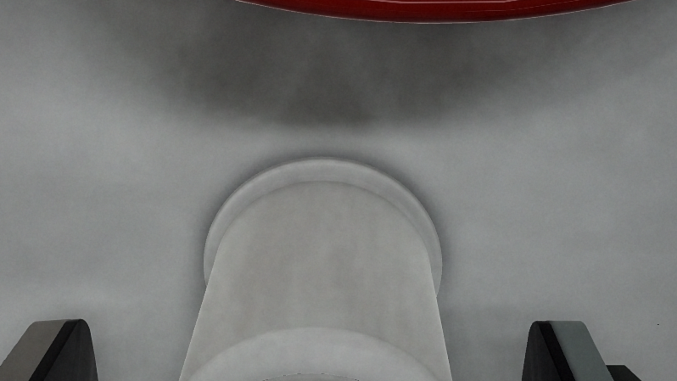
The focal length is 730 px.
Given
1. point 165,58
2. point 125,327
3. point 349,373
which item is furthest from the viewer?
point 125,327

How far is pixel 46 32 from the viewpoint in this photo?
12.3 centimetres

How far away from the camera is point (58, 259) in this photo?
140 mm

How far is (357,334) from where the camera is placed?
0.285 feet

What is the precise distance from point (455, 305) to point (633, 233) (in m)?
0.036

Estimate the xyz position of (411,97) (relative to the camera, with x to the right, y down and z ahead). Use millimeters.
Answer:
(13, -16, 127)

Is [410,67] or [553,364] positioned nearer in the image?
[553,364]

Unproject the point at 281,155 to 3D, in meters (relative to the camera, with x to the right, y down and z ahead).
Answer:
(-0.010, -0.006, 0.131)

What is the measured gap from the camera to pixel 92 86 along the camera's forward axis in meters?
0.126

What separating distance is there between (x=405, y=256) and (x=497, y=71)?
3.7 centimetres

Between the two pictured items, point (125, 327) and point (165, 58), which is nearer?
point (165, 58)

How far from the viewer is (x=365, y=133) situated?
0.130 meters

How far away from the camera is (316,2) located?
0.067 metres

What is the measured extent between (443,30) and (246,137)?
39 millimetres

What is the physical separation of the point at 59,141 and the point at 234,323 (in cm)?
5.9

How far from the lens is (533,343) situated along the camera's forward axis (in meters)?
0.103

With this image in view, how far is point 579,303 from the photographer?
14.3 cm
